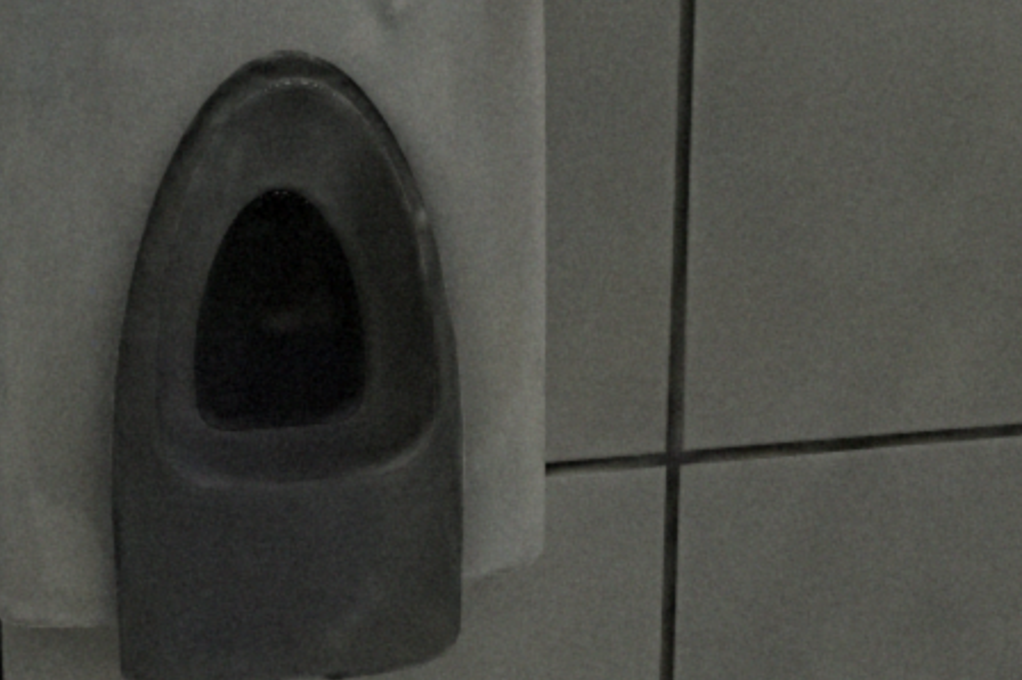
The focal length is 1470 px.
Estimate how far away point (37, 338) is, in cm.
32.0
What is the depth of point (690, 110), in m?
0.462
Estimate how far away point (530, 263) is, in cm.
35.7
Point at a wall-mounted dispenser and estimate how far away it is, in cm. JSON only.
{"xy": [347, 430], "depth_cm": 32.5}
